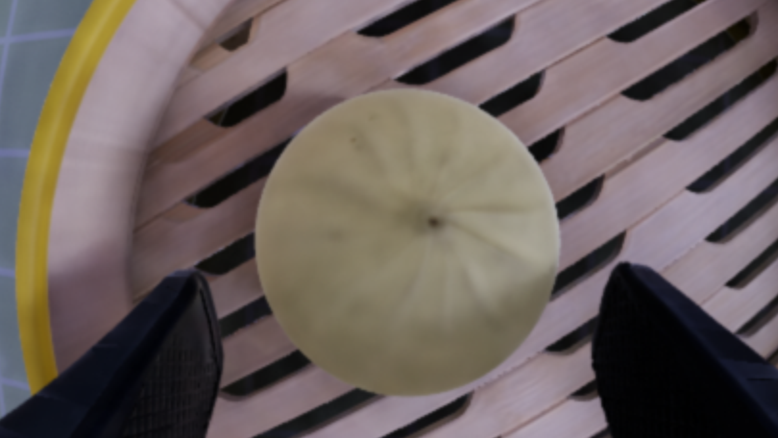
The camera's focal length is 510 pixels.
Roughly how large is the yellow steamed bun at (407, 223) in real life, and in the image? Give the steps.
Actual size ≈ 5.0 cm
Endpoints: (407, 88), (407, 397)
Apparent size = 397 - 88 = 309 px
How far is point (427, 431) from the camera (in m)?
0.109
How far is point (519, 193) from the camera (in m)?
0.077
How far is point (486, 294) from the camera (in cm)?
7.2
